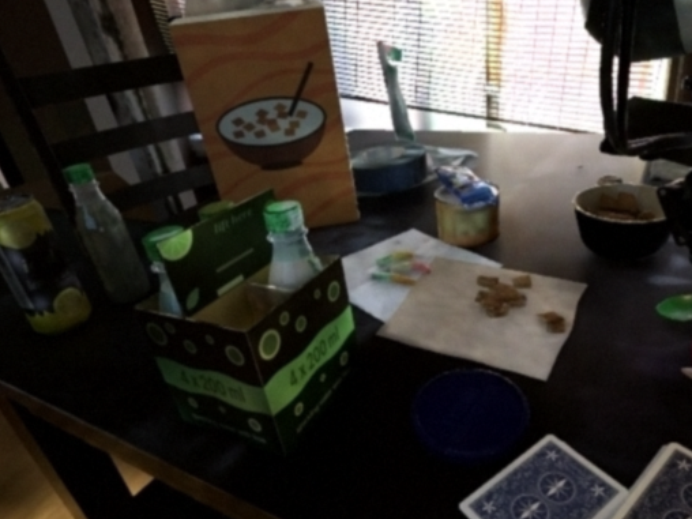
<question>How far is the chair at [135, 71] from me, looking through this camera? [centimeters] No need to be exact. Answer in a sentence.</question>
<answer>The chair at [135, 71] lies at roughly 121 centimetres from the camera.</answer>
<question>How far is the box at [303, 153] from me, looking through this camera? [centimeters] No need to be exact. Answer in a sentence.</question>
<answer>The box at [303, 153] lies at roughly 70 centimetres from the camera.</answer>
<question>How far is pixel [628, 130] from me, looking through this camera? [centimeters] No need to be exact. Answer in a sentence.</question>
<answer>Pixel [628, 130] lies at roughly 34 centimetres from the camera.</answer>
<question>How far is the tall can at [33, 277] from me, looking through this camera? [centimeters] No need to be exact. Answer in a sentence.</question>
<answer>The tall can at [33, 277] lies at roughly 56 centimetres from the camera.</answer>
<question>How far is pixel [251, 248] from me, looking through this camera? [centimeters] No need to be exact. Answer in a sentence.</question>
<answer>Pixel [251, 248] lies at roughly 39 centimetres from the camera.</answer>
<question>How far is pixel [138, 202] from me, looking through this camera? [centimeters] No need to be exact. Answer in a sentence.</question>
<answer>Pixel [138, 202] lies at roughly 125 centimetres from the camera.</answer>
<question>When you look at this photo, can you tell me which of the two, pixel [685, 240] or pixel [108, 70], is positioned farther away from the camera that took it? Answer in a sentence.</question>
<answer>For pixel [685, 240] versus pixel [108, 70], the deeper object is pixel [108, 70].</answer>
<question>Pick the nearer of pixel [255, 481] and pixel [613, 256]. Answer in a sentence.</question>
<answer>In this photo, of pixel [255, 481] and pixel [613, 256], the one closer to the camera is pixel [255, 481].</answer>
